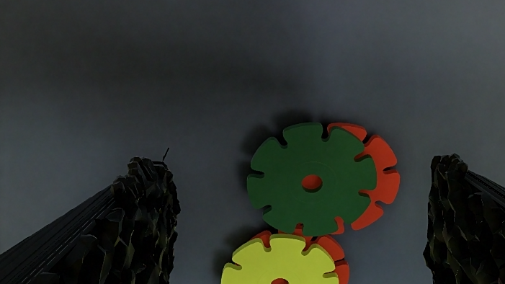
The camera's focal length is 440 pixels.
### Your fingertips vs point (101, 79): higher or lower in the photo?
lower

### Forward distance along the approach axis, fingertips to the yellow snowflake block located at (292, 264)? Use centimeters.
2.3cm

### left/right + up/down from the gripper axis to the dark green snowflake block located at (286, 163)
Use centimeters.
left 0.1cm, down 1.6cm

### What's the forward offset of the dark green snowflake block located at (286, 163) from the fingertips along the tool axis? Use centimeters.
2.7cm

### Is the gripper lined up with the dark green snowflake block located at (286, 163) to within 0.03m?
yes

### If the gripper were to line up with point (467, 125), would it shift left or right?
right

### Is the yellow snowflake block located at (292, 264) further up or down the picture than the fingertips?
down

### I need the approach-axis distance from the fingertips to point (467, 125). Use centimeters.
3.5cm

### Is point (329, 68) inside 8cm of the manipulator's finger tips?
yes

